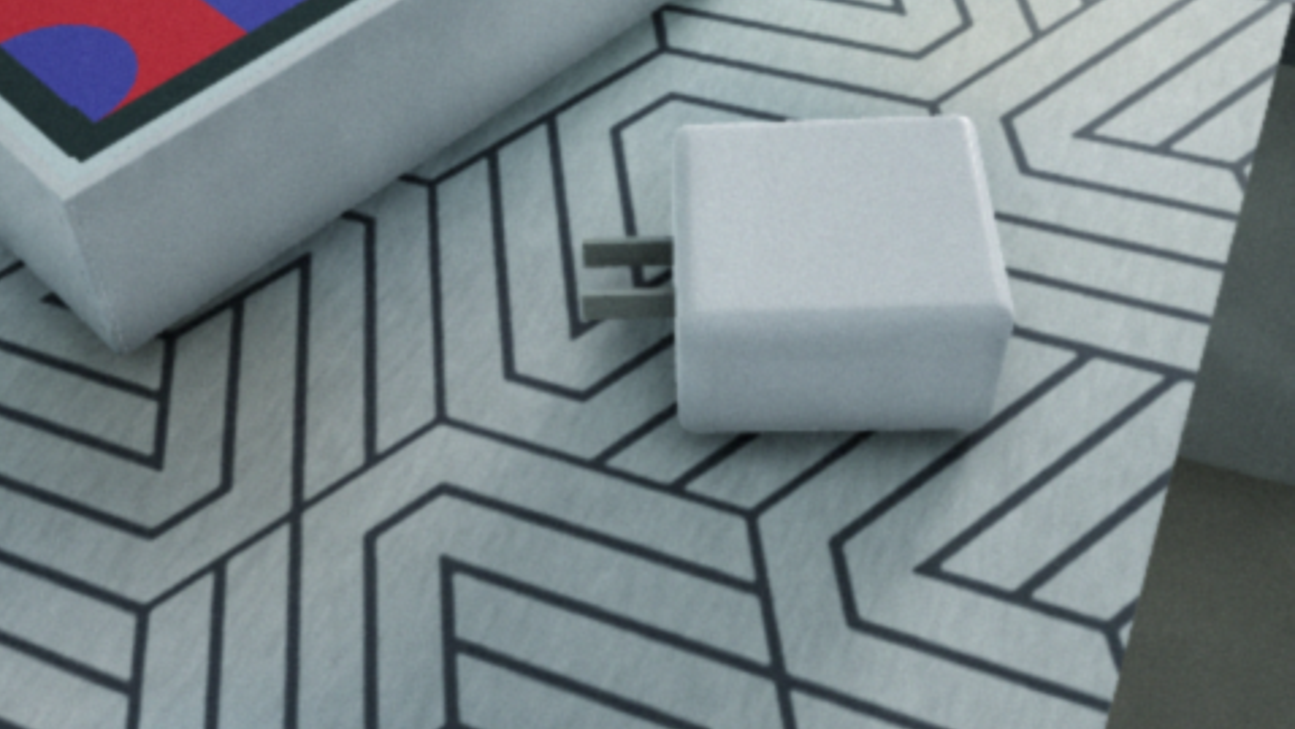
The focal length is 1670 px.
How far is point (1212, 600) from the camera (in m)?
1.085
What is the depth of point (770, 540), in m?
0.271
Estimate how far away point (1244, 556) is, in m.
1.103
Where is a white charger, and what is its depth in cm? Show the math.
Pixel: (803, 280)
Edges: (797, 122), (797, 430)
Size in the image = 430 - 122 = 308 px
True size ≈ 5.4 cm
Distance from the camera = focal length × true size / size in the image = 1670 × 5.4 / 308 = 29.3 cm
